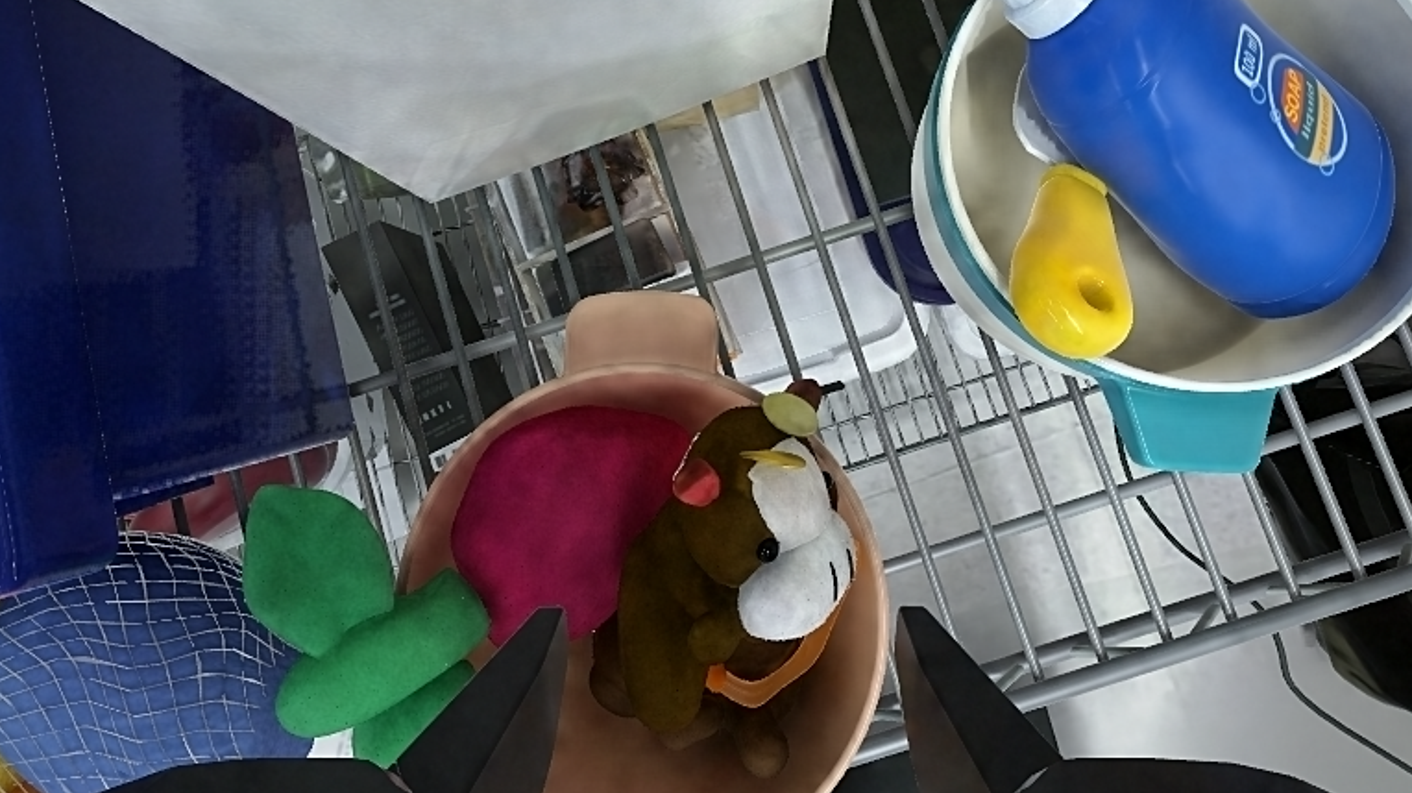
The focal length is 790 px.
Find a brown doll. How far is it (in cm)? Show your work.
Pixel: (751, 533)
Edge pixels: (672, 476), (792, 637)
Size in the image = √((792 − 672)² + (637 − 476)²) = 201 px
True size ≈ 4.2 cm
Distance from the camera = focal length × true size ÷ size in the image = 790 × 4.2 ÷ 201 = 16.5 cm
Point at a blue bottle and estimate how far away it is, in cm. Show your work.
Pixel: (1159, 61)
Edge pixels: (1103, 182), (1256, 14)
Size in the image = √((1256 − 1103)² + (182 − 14)²) = 227 px
True size ≈ 5.3 cm
Distance from the camera = focal length × true size ÷ size in the image = 790 × 5.3 ÷ 227 = 18.4 cm
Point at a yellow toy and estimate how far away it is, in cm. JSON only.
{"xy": [1058, 291], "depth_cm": 16.7}
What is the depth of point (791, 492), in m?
0.17
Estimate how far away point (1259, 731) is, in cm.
90.3
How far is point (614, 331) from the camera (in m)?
0.20
